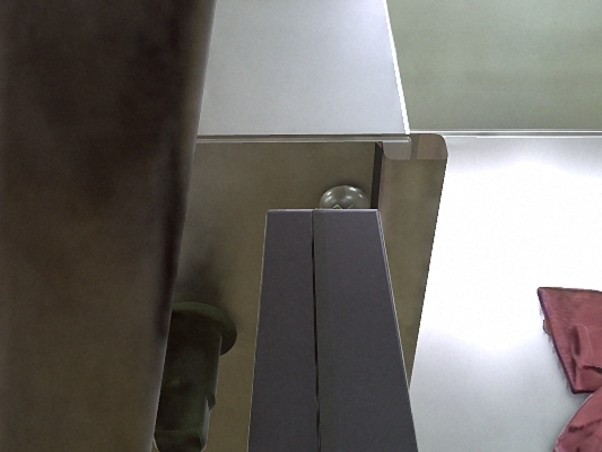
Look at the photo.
Prompt: At what distance from the camera does the point at (491, 344) appear (centimeters)? Roughly is fine.
Response: 104 cm.

Prompt: How much distance separates the camera from the point at (228, 448) (centimeters)? Roughly is fine.
Response: 19 cm.

Prompt: Range to the point at (473, 153) (centimeters)? Roughly is fine.
Response: 135 cm.

Prompt: Are the camera and the point at (314, 116) more than 20 cm apart? Write 1 for yes and 0 for no.
Response: 0

Prompt: How far does the point at (491, 344) sit from the point at (314, 116) (centimeters)? Roughly is fine.
Response: 97 cm.

Prompt: How far into the scene is the point at (410, 301), counting from the camera (centimeters)? Roughly is fine.
Response: 15 cm.

Prompt: Depth-wise, which is further back, the point at (268, 18) or the point at (372, 95)?
Response: The point at (268, 18).

